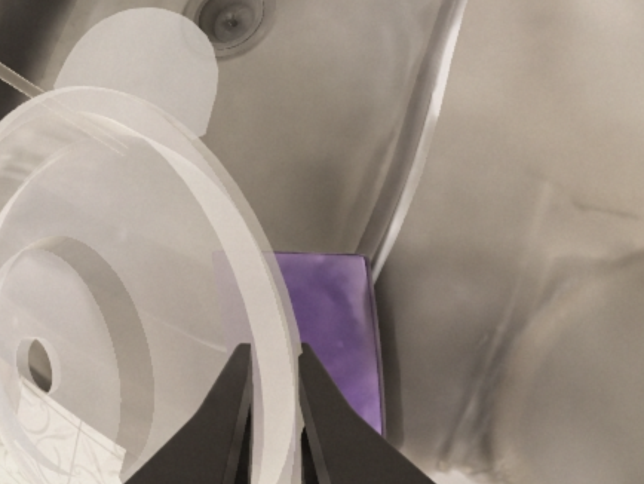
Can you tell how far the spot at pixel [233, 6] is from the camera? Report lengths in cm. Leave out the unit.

37.7

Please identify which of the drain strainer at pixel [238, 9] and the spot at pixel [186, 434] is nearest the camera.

spot at pixel [186, 434]

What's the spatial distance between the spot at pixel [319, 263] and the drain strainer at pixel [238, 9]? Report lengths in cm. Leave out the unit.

30.1

